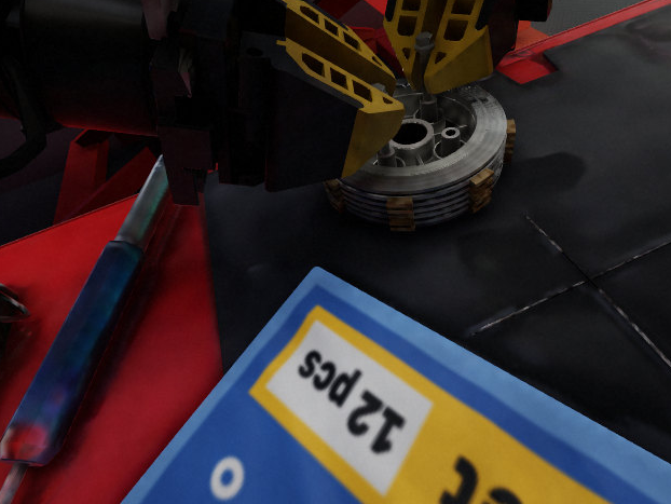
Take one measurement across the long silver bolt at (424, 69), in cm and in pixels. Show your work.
Real span ≈ 3.8 cm
Edges: (424, 32), (424, 101)
Apparent span = 101 - 32 = 69 px
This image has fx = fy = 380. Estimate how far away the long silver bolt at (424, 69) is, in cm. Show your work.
Depth = focal length * real span / apparent span = 380 * 3.8 / 69 = 20.9 cm
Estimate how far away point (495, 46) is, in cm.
21.3
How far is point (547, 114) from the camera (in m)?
0.257
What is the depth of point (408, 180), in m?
0.193
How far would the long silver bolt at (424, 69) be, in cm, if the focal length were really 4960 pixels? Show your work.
Depth = focal length * real span / apparent span = 4960 * 3.8 / 69 = 273.2 cm
